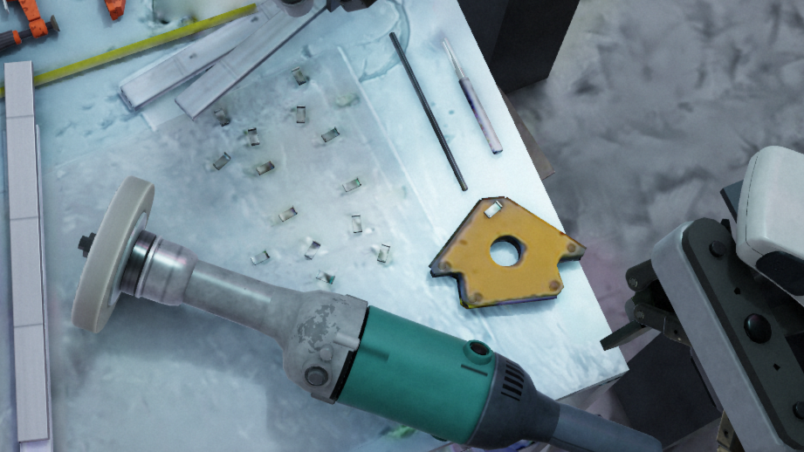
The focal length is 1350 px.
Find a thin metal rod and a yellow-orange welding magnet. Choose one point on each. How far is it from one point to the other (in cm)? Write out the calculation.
Thin metal rod: pixel (440, 137), depth ≈ 127.6 cm
Yellow-orange welding magnet: pixel (553, 248), depth ≈ 123.5 cm
Difference across the image ≈ 14.5 cm
Depth difference = 127.6 − 123.5 = 4.1 cm
Straight-line distance = √(difference across the image² + depth difference²) = √(14.5² + 4.1²) = 15.1 cm
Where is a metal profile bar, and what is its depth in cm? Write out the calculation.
Location: (24, 190)
Edges: (19, 62), (33, 441)
Span in the image = √((33 − 19)² + (441 − 62)²) = 379 px
Physical span ≈ 35.3 cm
Depth = focal length × physical span ÷ span in the image = 1350 × 35.3 ÷ 379 = 125.7 cm
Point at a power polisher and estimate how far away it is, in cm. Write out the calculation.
Location: (124, 256)
Edges: (79, 242), (661, 447)
Span in the image = √((661 − 79)² + (447 − 242)²) = 617 px
Physical span ≈ 52.2 cm
Depth = focal length × physical span ÷ span in the image = 1350 × 52.2 ÷ 617 = 114.2 cm
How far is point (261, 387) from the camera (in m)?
1.19
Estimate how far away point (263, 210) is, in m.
1.25
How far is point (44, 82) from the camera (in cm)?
127.5
